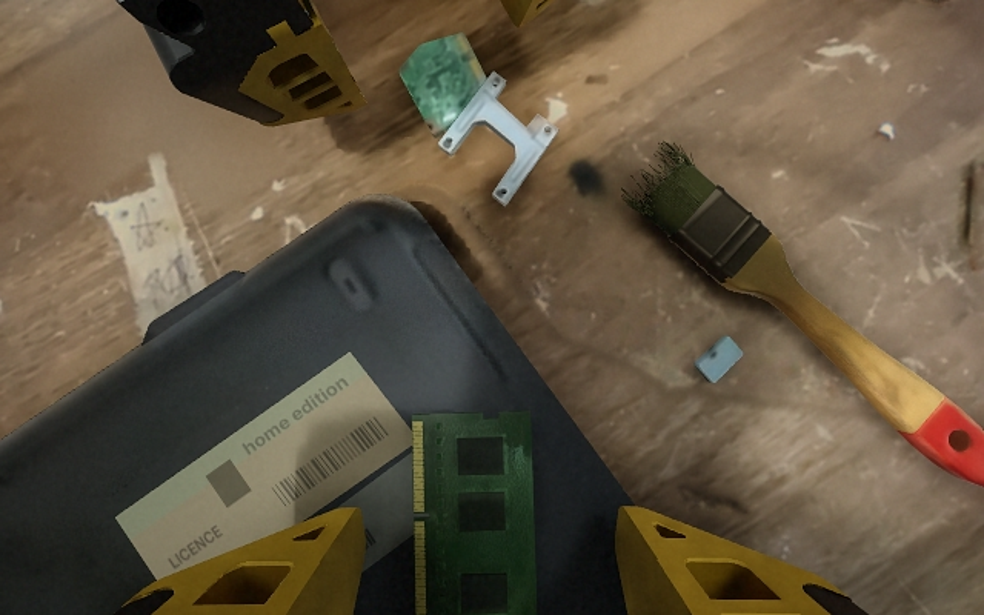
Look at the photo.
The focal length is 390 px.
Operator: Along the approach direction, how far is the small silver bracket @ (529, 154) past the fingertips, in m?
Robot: 0.074 m
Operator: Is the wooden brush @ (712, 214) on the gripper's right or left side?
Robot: right
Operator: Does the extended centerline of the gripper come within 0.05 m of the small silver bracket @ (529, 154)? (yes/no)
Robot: no
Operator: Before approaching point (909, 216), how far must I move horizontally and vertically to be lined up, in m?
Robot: 0.143 m to the right and 0.061 m up
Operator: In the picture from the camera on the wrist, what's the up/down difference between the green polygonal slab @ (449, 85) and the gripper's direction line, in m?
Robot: 0.102 m up
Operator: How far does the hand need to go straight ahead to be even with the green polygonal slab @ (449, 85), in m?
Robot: 0.084 m
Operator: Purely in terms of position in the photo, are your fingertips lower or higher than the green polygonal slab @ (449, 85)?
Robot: lower
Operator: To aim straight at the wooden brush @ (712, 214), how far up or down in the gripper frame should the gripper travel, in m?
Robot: 0.062 m up
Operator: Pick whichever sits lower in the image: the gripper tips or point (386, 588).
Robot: point (386, 588)
